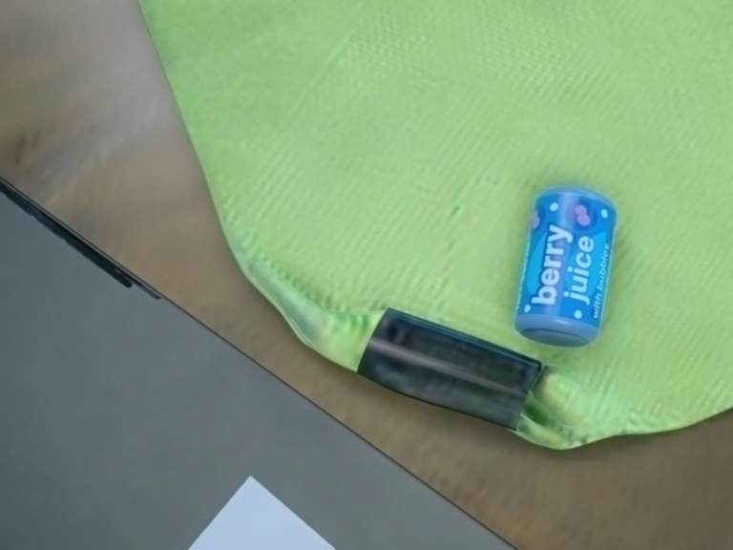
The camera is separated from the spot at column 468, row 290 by 388 mm.
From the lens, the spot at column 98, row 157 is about 415 mm away.
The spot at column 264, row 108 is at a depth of 410 mm.
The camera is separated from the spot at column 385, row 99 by 406 mm.
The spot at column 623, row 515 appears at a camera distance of 370 mm.
